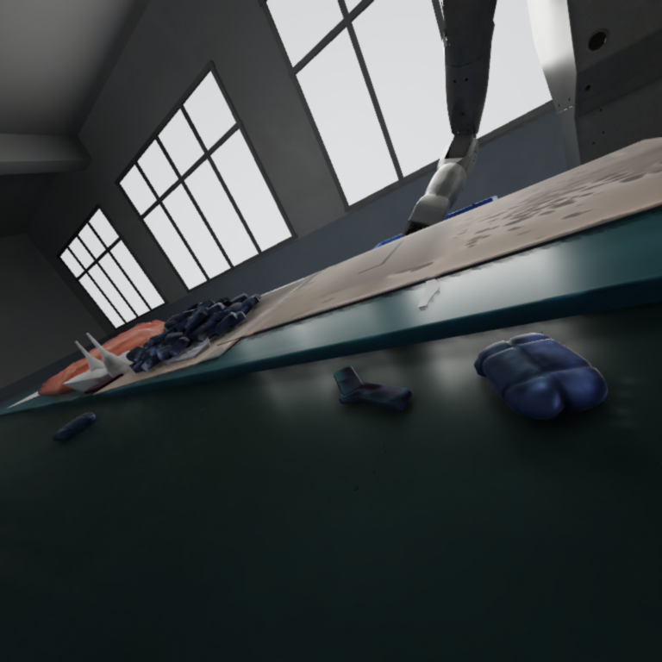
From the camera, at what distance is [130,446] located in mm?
282

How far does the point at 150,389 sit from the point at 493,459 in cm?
48.2

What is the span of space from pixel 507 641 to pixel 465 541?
2.3 centimetres

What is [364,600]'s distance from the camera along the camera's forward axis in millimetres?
87

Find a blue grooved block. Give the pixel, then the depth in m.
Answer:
[536, 375], 0.114 m

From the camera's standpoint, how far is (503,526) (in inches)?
3.45

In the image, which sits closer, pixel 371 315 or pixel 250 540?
pixel 250 540

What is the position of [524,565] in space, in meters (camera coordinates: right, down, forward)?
(0.053, 0.065, 0.078)

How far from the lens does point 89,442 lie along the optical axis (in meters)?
0.35

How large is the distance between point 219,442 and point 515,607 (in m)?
0.19

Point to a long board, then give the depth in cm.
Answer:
(443,253), 32.7 cm

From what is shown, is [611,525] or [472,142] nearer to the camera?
[611,525]

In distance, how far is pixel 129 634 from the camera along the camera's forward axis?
110 mm

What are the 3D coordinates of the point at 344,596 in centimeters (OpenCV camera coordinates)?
(0.4, 8.5, 9.0)

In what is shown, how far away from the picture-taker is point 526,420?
0.12 metres

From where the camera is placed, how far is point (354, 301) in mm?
317

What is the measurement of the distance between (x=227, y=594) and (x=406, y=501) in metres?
0.08

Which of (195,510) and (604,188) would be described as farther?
(604,188)

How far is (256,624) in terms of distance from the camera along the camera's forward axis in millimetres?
94
